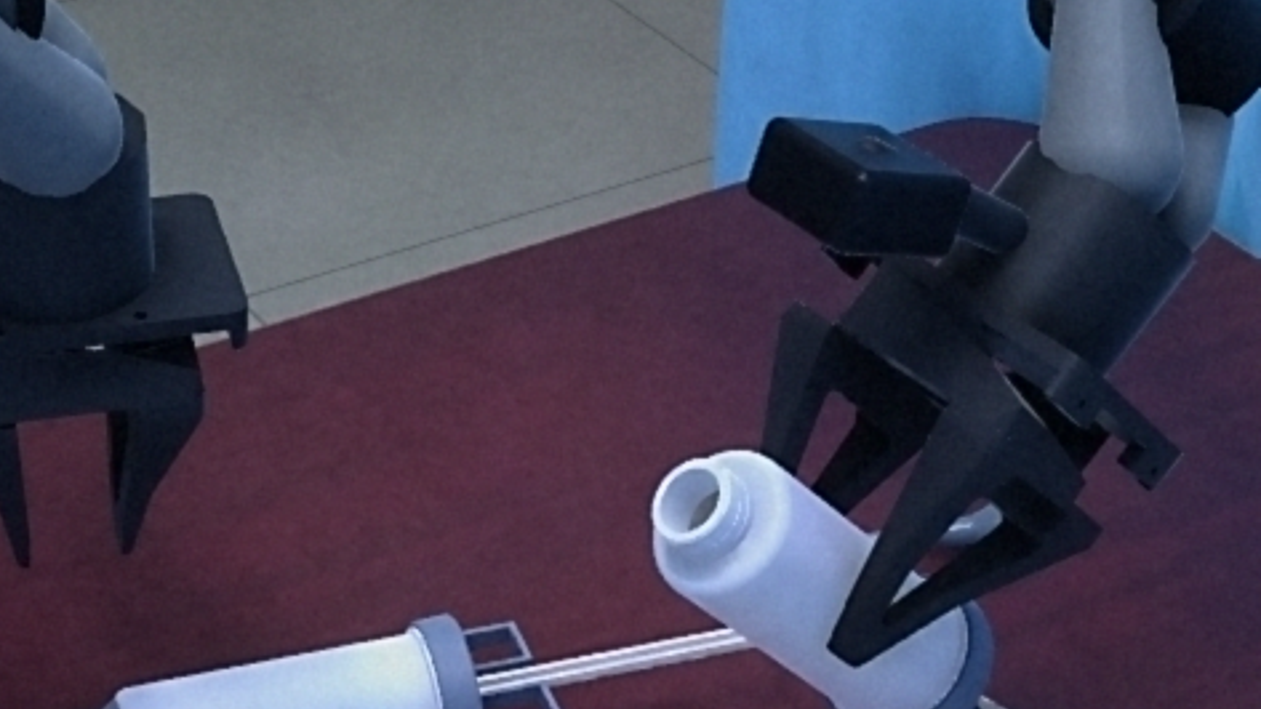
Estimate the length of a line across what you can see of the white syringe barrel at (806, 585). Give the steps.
Real size: about 4.3 cm
Edge pixels: (759, 648), (853, 524)
Size in pixels = sqrt((853 - 759)^2 + (648 - 524)^2) = 156 px
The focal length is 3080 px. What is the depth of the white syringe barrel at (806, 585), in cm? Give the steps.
Distance = focal length * real size / size in pixels = 3080 * 4.3 / 156 = 84.9 cm
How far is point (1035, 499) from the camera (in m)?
0.84
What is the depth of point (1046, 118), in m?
0.84
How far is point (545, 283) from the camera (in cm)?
125.7
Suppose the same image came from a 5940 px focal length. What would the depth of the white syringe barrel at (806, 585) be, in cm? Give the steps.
Distance = focal length * real size / size in pixels = 5940 * 4.3 / 156 = 163.7 cm
